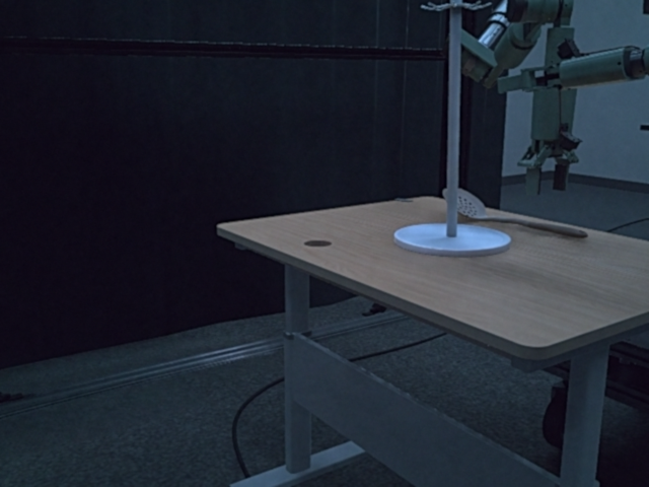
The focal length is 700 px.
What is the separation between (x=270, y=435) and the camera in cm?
180.2

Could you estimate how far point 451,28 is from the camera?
3.894 feet

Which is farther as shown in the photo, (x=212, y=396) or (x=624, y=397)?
(x=212, y=396)

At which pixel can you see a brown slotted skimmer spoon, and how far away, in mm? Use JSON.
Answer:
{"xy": [478, 205], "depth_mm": 1511}

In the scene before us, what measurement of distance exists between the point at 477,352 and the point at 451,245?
1222 millimetres

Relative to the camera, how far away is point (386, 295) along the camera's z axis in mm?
987

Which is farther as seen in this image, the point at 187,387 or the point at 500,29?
the point at 187,387

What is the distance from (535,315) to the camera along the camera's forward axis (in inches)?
35.30

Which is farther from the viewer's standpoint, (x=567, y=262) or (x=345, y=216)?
(x=345, y=216)

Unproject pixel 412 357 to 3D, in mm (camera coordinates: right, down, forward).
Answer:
(288, 375, 2298)

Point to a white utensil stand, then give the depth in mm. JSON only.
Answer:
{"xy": [469, 238], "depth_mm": 1253}

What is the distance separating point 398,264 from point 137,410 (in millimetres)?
1111

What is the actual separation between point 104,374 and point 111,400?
185mm

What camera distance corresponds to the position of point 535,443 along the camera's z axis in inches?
69.59

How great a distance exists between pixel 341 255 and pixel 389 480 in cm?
68.4

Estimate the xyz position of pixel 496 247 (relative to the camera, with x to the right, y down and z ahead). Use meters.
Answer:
(0.293, 0.006, 1.192)

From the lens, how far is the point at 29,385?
208.8 cm

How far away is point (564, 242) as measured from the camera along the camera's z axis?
1.275 meters

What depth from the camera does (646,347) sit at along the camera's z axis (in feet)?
4.657
